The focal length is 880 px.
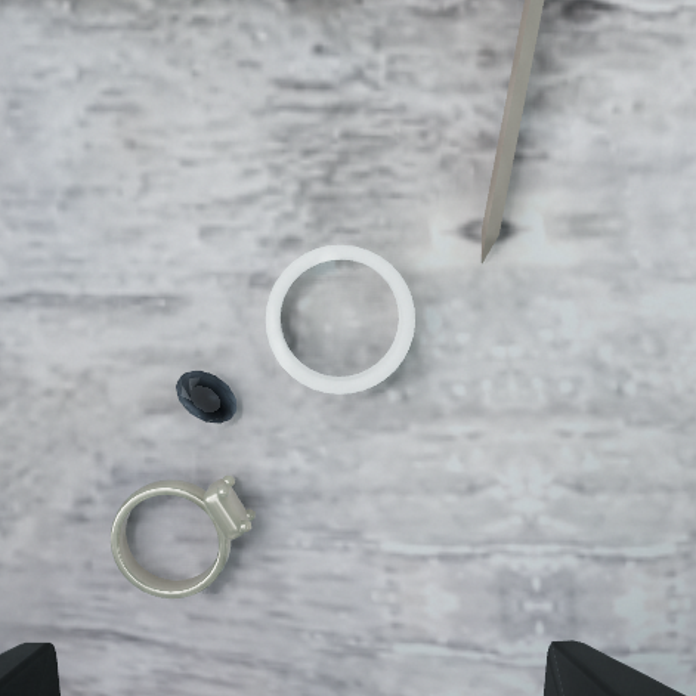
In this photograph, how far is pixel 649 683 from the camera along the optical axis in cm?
6.5

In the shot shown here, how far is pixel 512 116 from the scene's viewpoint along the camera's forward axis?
0.394ft

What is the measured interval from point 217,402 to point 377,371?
2.3 centimetres

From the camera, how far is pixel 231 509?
0.12 meters

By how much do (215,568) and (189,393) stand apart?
0.085ft

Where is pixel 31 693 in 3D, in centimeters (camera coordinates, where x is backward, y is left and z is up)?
(-7.1, 2.6, -2.8)

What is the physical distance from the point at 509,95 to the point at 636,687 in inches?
3.24

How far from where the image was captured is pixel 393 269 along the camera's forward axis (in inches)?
4.86

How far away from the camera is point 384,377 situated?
125 millimetres

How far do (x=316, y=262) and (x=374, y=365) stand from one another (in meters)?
0.02

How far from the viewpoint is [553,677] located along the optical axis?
0.255 feet

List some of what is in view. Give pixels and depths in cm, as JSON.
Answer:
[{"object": "black oval gem", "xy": [201, 384], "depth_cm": 12.5}, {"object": "white ring", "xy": [370, 379], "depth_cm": 12.5}]

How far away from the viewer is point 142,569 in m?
0.13

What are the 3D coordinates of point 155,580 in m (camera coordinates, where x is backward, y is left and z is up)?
(-0.130, 0.029, -0.035)

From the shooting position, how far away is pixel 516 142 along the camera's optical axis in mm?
121
